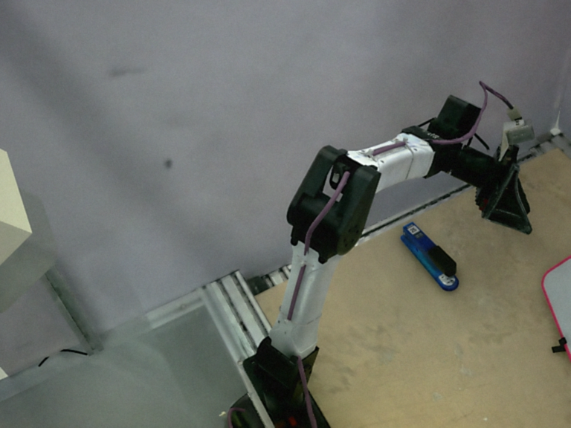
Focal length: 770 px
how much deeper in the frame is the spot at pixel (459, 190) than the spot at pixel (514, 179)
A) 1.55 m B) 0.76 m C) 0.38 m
C) 0.38 m
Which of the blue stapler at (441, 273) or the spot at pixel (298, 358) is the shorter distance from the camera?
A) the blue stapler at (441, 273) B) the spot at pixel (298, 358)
B) the spot at pixel (298, 358)
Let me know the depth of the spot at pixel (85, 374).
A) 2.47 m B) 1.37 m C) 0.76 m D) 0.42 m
B) 1.37 m
